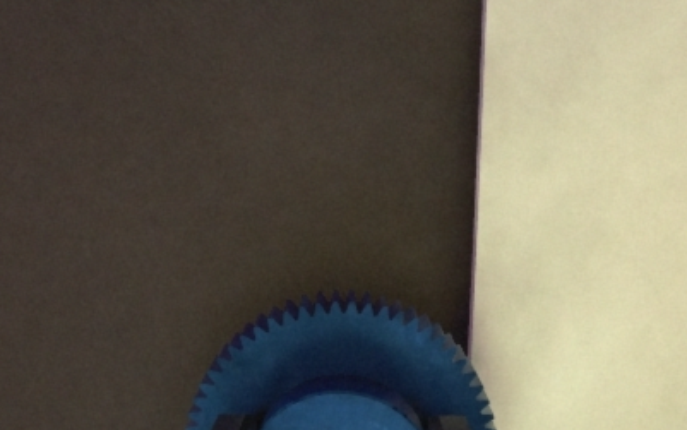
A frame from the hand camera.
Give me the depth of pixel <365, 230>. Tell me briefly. That's 18.3 cm.
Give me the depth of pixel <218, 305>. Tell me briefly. That's 18.5 cm.
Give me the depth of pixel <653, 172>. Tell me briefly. That's 17.4 cm.
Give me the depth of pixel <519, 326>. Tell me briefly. That's 17.9 cm.
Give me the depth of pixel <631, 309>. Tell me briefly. That's 17.8 cm.
